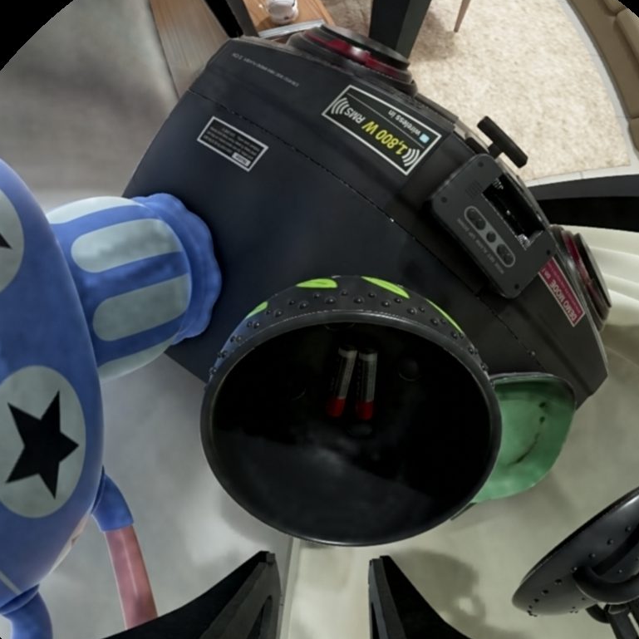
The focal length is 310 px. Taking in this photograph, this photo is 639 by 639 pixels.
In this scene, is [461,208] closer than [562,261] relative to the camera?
Yes

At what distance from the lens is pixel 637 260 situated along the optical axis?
490 mm

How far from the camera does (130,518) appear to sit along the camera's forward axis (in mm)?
92

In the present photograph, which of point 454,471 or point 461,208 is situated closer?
point 454,471

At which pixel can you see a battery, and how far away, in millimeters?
(340,394), 171 millimeters

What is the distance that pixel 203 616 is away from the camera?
0.102 feet

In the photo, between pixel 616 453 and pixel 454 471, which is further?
pixel 616 453

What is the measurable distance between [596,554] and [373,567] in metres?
0.11

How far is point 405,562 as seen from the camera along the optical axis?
0.24m

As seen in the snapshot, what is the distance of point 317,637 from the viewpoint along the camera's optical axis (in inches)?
4.80

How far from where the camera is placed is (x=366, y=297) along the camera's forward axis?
98 millimetres

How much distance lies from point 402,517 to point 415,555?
0.712 feet

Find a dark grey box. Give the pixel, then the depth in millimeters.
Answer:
(474,229), 169 millimeters

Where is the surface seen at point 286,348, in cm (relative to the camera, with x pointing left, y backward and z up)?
(1.9, -17.5, -1.6)

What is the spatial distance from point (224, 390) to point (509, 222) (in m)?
0.20

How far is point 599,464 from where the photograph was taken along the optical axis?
193mm

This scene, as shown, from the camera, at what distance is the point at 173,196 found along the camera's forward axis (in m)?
0.20

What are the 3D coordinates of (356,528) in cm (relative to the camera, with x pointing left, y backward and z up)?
(-1.7, -13.1, -10.6)

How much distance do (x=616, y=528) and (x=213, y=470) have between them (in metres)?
0.17
